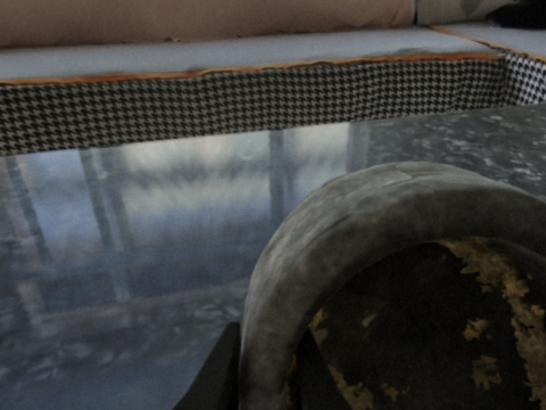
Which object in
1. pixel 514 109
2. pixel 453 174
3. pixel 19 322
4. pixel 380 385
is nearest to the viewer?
pixel 453 174

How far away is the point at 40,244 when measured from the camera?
1.122 feet

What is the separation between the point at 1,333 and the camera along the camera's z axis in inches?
10.30

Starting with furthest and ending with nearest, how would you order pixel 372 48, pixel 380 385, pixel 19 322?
pixel 372 48, pixel 19 322, pixel 380 385

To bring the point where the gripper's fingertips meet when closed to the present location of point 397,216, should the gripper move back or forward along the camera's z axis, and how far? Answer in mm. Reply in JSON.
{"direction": "back", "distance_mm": 31}

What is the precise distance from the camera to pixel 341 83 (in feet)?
3.891

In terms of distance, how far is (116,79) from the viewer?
3.421ft

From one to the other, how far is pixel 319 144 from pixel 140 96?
2.359 ft

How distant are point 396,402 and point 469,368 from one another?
0.094 feet

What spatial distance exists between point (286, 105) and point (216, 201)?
0.839m

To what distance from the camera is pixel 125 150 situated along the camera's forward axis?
504mm

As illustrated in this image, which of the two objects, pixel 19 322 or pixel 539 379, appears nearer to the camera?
pixel 539 379

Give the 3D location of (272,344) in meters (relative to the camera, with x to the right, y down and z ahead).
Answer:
(0.000, 0.033, 0.100)

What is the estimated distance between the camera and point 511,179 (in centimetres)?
42.4

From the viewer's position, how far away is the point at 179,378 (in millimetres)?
231

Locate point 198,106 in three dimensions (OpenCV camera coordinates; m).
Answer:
(-0.201, -0.266, 1.123)

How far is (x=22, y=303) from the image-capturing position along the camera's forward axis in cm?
28.4

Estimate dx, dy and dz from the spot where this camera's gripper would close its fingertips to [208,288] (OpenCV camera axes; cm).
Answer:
(-4.4, 2.0, 16.8)

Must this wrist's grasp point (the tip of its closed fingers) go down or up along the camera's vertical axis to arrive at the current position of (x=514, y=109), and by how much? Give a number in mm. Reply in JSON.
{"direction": "up", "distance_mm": 180}

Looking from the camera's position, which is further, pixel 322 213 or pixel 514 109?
pixel 514 109

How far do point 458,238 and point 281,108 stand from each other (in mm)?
1101

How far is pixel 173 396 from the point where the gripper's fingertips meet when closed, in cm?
12.6

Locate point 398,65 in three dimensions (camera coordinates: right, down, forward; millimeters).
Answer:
(364, -404, 1197)

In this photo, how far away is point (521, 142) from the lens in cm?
50.5

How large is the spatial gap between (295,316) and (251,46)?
135.6 centimetres

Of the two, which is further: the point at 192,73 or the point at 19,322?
the point at 192,73

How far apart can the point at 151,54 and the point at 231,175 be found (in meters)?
0.968
